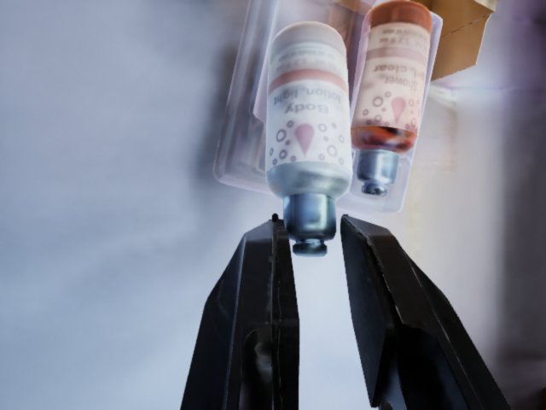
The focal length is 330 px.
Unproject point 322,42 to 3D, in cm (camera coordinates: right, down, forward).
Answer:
(1.6, -5.4, 10.8)

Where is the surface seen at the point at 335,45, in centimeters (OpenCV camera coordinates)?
(2.1, -5.4, 11.0)

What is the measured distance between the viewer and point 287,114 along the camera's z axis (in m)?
0.103

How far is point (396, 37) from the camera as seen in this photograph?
0.127m

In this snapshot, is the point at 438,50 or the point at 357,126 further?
the point at 438,50

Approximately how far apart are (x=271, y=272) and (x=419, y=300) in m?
0.028

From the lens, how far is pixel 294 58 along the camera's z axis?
4.19 inches

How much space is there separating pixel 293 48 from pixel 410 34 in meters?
0.052

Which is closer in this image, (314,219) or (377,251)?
(377,251)

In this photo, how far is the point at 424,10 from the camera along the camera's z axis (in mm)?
128

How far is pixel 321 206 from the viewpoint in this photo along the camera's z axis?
0.099 meters

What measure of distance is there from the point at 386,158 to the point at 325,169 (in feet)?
0.159

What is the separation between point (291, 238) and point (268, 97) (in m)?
0.050

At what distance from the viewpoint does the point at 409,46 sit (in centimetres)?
12.7

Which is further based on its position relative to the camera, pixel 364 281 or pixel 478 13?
pixel 478 13

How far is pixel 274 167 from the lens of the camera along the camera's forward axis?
4.01 inches

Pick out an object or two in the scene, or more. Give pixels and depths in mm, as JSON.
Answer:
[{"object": "orange bottle", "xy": [398, 81], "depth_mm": 127}, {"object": "white bottle", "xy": [293, 116], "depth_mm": 101}]

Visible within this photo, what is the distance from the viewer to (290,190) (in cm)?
10.1
